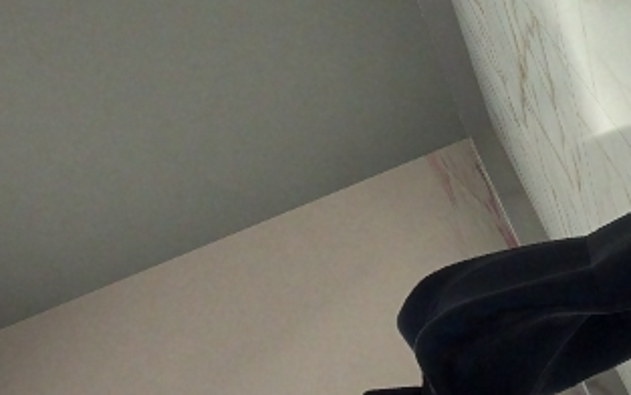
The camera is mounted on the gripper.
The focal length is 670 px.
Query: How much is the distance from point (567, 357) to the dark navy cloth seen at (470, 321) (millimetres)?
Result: Looks like 47 millimeters.
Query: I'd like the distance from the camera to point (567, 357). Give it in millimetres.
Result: 146 millimeters from the camera.
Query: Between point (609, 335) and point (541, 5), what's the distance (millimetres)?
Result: ~837 millimeters
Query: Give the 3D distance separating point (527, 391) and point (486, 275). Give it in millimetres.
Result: 29 millimeters
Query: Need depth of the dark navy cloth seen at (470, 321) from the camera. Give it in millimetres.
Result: It's 113 millimeters away.
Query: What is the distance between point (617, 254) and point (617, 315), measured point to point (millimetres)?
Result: About 46 millimeters.
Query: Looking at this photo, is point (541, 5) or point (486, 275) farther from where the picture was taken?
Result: Point (541, 5) is further.
